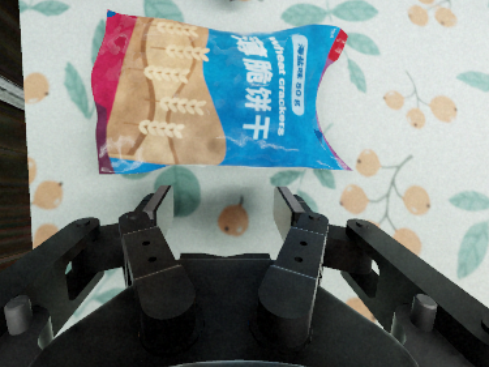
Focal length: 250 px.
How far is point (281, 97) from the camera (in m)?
0.162
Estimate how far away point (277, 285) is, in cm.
6.0
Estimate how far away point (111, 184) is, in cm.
17.3
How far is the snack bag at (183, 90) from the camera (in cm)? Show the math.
Physical size: about 15.2 cm
Opposite edges: (92, 92), (318, 88)
Size in pixels = sqrt((318 - 92)^2 + (92 - 88)^2) = 226 px
Distance from the camera = focal length * physical size / size in pixels = 250 * 15.2 / 226 = 16.8 cm
